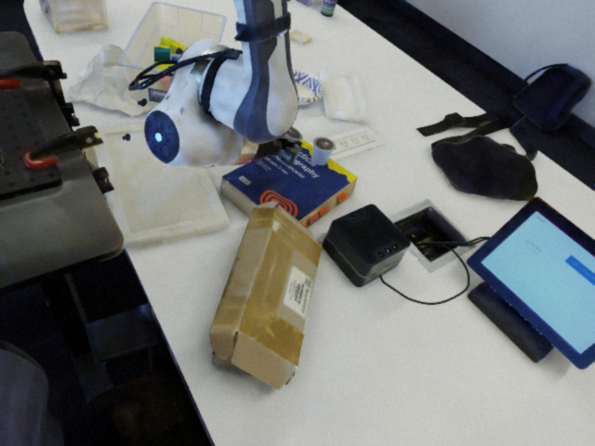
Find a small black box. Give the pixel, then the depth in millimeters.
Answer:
[356,247], 754 millimeters

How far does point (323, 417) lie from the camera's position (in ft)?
2.033

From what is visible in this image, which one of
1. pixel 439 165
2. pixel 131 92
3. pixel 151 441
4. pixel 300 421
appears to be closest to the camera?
pixel 300 421

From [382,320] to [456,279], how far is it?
0.676 ft

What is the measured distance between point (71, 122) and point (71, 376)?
0.854 metres

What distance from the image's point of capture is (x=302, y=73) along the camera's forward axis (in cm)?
118.3

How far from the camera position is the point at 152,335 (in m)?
0.776

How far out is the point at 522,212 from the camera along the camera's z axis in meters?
0.772

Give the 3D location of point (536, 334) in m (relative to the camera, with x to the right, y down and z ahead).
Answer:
(0.444, 0.208, 0.768)

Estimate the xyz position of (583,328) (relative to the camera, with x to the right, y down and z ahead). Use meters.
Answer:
(0.488, 0.180, 0.707)

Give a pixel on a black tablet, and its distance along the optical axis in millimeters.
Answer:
(550, 252), 743 millimeters

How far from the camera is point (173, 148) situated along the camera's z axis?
544mm

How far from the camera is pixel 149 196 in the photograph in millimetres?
815

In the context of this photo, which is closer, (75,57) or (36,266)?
(36,266)

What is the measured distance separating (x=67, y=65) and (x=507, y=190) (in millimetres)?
1142

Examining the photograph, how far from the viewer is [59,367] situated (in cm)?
128.5

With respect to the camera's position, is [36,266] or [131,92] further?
[131,92]

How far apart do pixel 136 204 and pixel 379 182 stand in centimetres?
55.0

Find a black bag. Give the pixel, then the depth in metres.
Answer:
(460, 158), 1.043 metres

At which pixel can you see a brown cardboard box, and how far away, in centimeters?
[272,344], 59.2 centimeters

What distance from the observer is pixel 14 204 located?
0.576 meters
